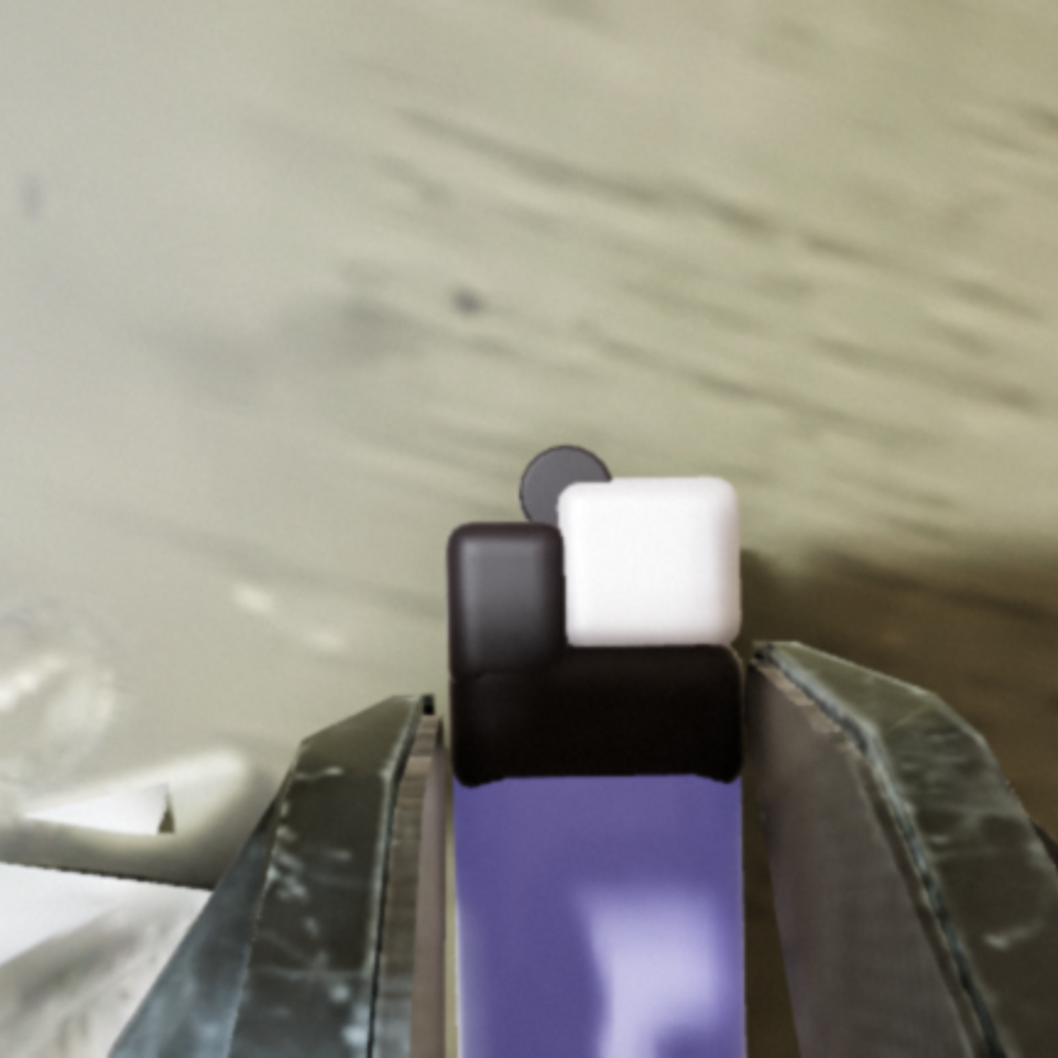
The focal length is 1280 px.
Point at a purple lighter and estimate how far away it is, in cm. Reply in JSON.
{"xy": [635, 794], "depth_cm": 9.4}
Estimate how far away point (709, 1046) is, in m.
0.094
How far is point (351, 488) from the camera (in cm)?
12.8
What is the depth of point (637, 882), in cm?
9.4
